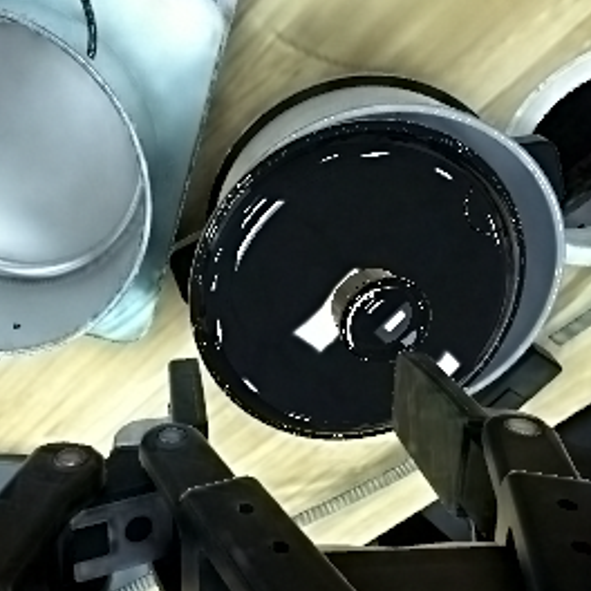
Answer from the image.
<question>Which one's further back, the spot at pixel (x=164, y=516) or the spot at pixel (x=249, y=70)?</question>
<answer>Depth comparison of the spot at pixel (x=164, y=516) and the spot at pixel (x=249, y=70): the farther is the spot at pixel (x=249, y=70).</answer>
<question>Which one's further back, the spot at pixel (x=366, y=538) or the spot at pixel (x=251, y=68)?</question>
<answer>Depth comparison of the spot at pixel (x=366, y=538) and the spot at pixel (x=251, y=68): the farther is the spot at pixel (x=366, y=538).</answer>
<question>Which one's further back, the spot at pixel (x=305, y=504) or the spot at pixel (x=571, y=198)?</question>
<answer>Depth comparison of the spot at pixel (x=305, y=504) and the spot at pixel (x=571, y=198): the farther is the spot at pixel (x=571, y=198).</answer>
<question>Say the depth of the spot at pixel (x=538, y=374). In m, please.</question>
<answer>The range from the camera to the spot at pixel (x=538, y=374) is 0.328 m.</answer>
